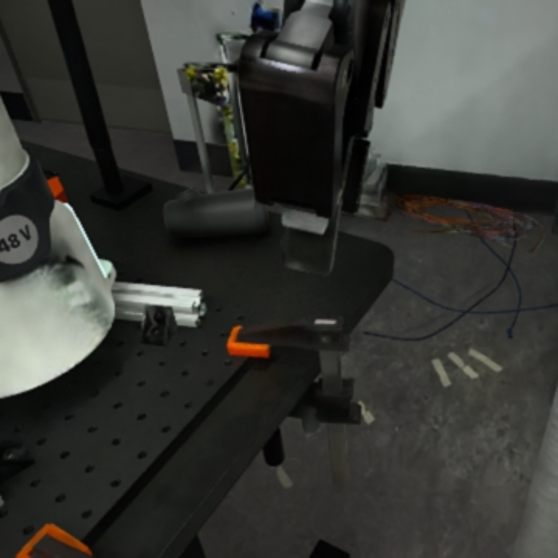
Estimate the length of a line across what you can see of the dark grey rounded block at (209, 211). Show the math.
True span ≈ 11.4 cm
Endpoints: (164, 211), (267, 211)
Span in pixels = 267 − 164 = 103 px
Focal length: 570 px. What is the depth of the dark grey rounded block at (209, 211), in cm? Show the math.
Distance = focal length × true span / span in pixels = 570 × 11.4 / 103 = 63.1 cm
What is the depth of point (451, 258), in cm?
204.6
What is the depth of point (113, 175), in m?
0.706
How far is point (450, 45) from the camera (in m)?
1.963
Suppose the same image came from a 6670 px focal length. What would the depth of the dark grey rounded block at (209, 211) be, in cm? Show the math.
Distance = focal length × true span / span in pixels = 6670 × 11.4 / 103 = 738.2 cm
